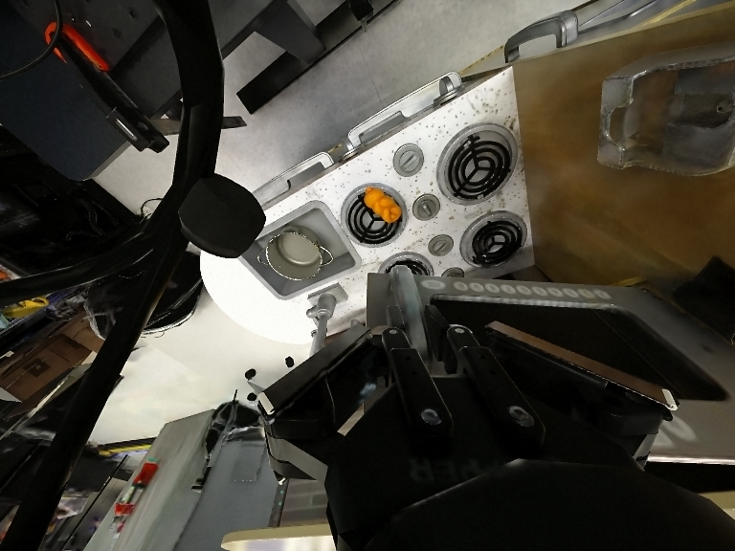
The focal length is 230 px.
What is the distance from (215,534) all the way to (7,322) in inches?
49.08

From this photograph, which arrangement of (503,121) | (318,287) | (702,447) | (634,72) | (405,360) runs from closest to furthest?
(405,360), (702,447), (634,72), (503,121), (318,287)

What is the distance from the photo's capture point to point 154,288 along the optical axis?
55 millimetres

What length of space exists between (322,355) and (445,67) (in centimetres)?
101.2

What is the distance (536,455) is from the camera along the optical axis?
0.201 ft

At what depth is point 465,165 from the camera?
0.398 m

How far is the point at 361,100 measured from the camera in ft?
2.685

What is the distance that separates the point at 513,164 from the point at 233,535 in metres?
0.656

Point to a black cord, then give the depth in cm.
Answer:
(25,67), 20.4 cm

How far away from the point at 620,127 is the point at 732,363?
0.216m

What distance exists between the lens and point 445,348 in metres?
0.129

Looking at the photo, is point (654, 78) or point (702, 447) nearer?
point (702, 447)

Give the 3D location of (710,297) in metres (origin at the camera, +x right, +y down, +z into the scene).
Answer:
(0.290, 0.019, 0.198)

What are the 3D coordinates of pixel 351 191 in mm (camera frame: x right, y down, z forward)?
(-30, -158, 443)

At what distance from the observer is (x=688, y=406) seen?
0.153 meters

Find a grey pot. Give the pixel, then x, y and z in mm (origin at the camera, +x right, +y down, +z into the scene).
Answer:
(288, 260), at (-207, -39, 613)

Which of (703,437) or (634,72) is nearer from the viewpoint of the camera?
(703,437)

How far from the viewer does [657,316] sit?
0.222m

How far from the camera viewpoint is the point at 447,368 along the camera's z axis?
0.416 feet
